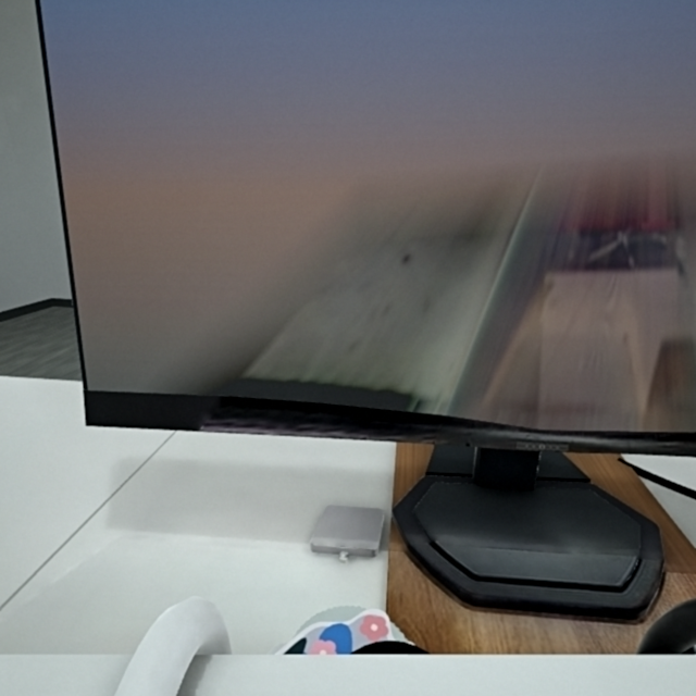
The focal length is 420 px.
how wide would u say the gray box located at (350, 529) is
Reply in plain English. Roughly 5.6 cm.
